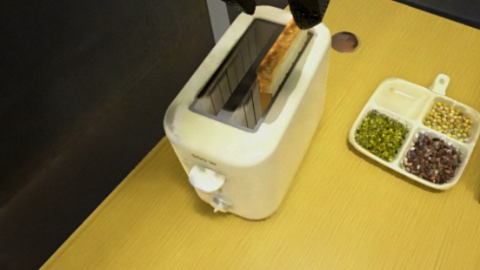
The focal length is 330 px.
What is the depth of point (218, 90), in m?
0.390
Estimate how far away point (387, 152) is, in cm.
49.1
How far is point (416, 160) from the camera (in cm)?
48.8
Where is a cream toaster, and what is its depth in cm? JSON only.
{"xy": [224, 120], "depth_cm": 34.1}
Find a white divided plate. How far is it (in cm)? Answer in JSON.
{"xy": [410, 97], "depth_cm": 55.5}
